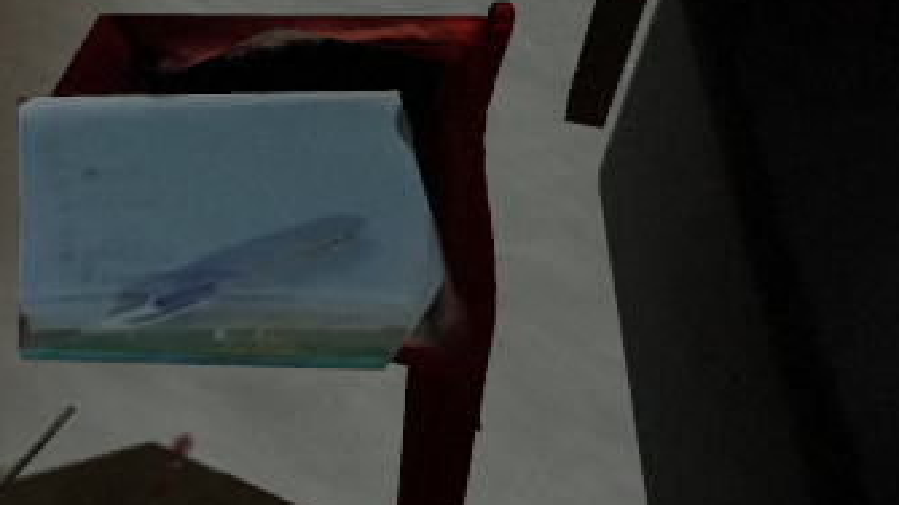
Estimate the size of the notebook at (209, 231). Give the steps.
Real size ≈ 20.5 cm
Edges: (19, 231), (434, 231)
Apparent size = 434 − 19 = 415 px
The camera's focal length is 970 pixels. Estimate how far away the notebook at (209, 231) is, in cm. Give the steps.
Depth = focal length × real size ÷ apparent size = 970 × 20.5 ÷ 415 = 47.9 cm
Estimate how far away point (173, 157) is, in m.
0.512
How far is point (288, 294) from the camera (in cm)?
46.0
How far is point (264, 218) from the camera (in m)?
0.487
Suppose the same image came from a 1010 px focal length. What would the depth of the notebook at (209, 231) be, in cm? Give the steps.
Depth = focal length × real size ÷ apparent size = 1010 × 20.5 ÷ 415 = 49.9 cm
